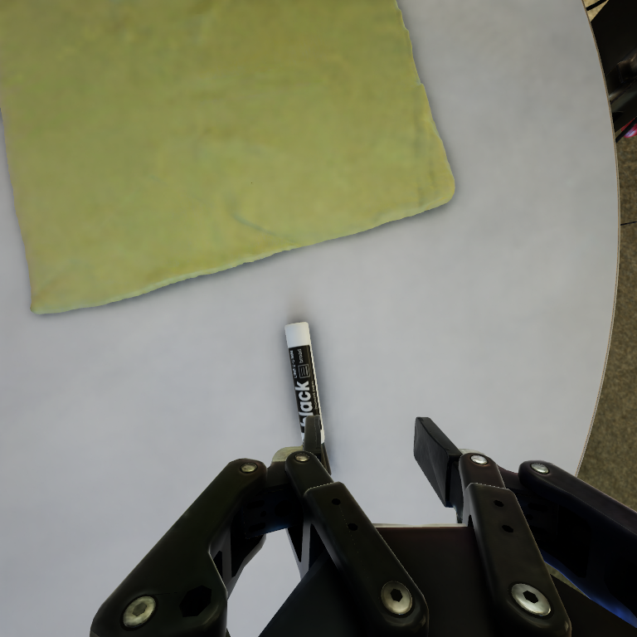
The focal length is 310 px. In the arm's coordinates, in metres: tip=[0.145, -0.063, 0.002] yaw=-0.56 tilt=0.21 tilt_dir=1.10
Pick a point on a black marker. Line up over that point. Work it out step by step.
Black marker: pixel (301, 382)
Going straight down, the gripper lands at: (347, 402)
Offset right in the picture ≈ -0.036 m
Offset up in the picture ≈ 0.016 m
Picture right, in the arm's axes = (cos(yaw), sin(yaw)) = (cos(-0.56), sin(-0.56)) = (0.847, -0.531)
Picture up, in the arm's axes = (-sin(yaw), cos(yaw)) = (0.531, 0.847)
Move = offset right × picture right + offset up × picture up = -0.036 × (0.847, -0.531) + 0.016 × (0.531, 0.847) = (-0.022, 0.033) m
New position = tip + move = (0.145, -0.063) + (-0.022, 0.033) = (0.123, -0.030) m
Length of the move = √((-0.022)² + 0.033²) = 0.040 m
Lined up already (within 0.02 m)? 0.040 ≥ 0.02, so no
